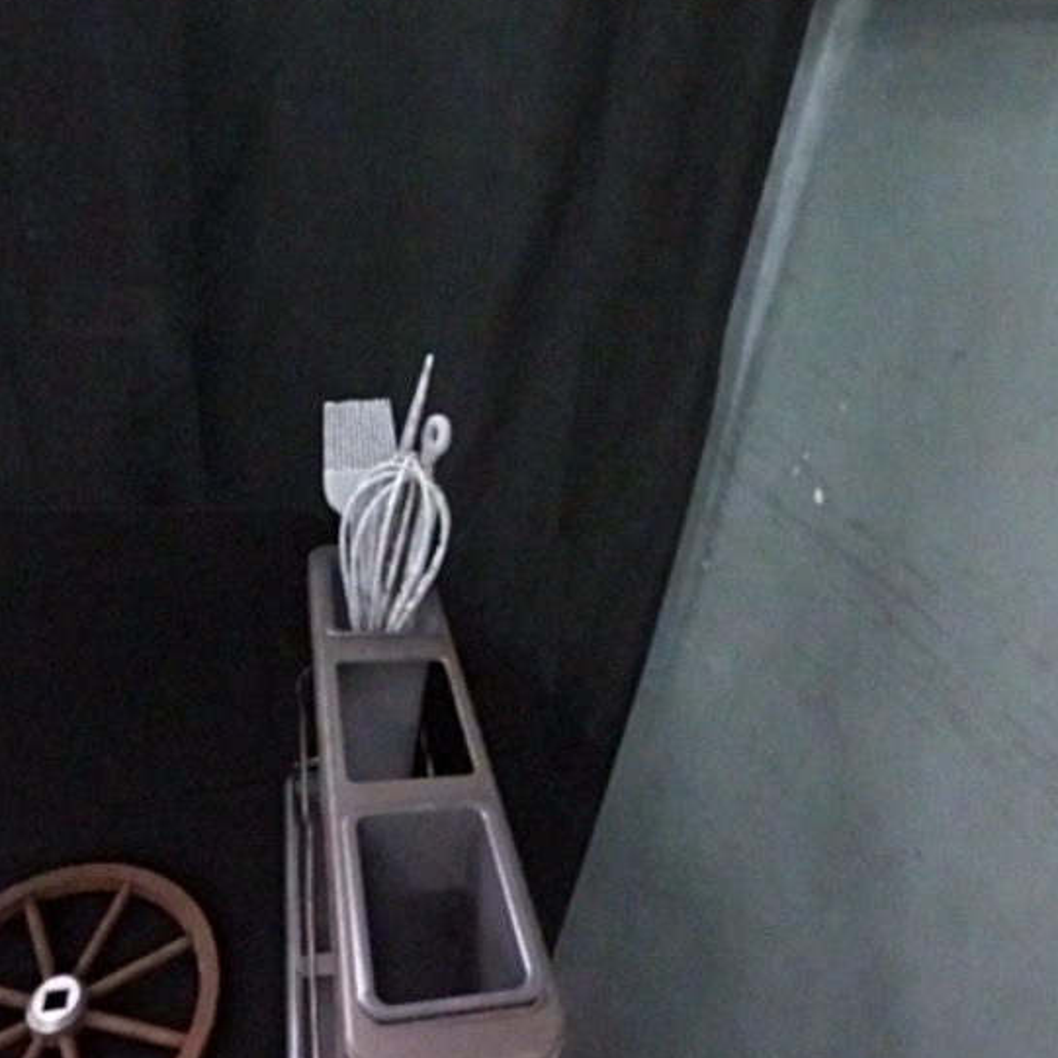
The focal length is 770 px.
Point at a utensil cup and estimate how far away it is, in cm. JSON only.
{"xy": [450, 947], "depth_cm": 28.9}
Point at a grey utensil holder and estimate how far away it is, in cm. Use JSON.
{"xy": [374, 1051], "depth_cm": 19.0}
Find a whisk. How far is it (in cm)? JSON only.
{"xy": [354, 593], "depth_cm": 32.0}
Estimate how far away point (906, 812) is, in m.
0.427
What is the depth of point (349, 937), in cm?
21.4
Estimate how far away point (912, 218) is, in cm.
42.3
